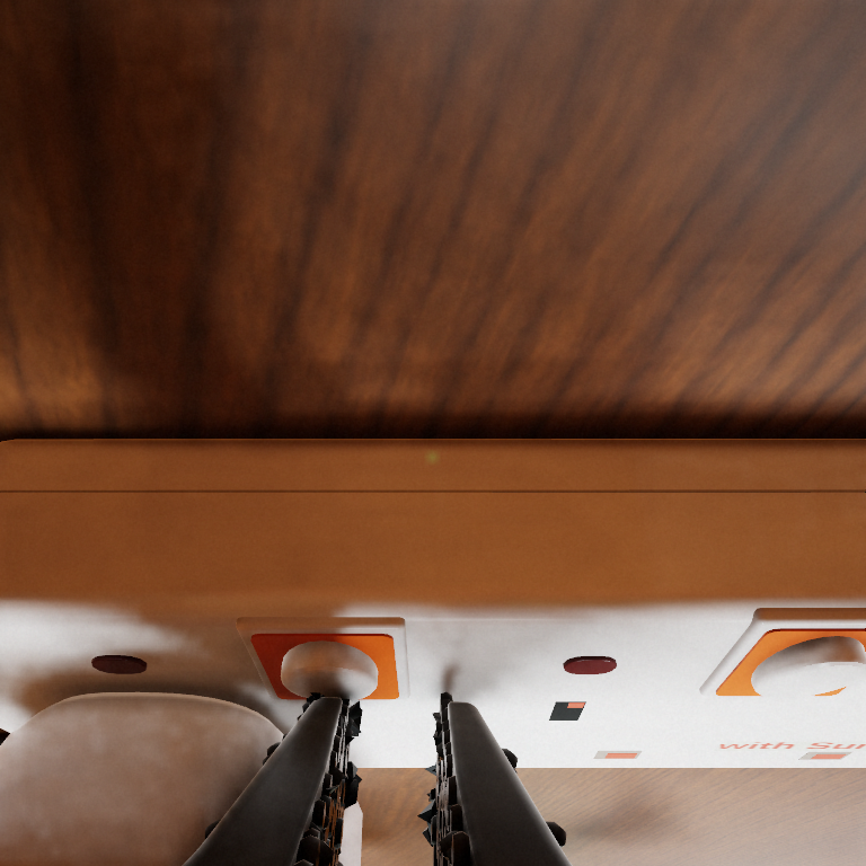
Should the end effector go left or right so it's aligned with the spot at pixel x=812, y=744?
right
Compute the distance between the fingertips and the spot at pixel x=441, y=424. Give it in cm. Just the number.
3.9
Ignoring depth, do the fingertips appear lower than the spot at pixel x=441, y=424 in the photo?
yes
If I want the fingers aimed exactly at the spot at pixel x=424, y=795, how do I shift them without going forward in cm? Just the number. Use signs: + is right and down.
[0.2, 13.3]
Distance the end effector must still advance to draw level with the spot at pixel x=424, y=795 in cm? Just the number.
10.9
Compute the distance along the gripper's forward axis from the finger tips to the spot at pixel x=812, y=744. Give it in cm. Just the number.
1.7
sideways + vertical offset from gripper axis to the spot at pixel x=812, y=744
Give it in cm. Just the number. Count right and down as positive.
[6.2, 1.8]
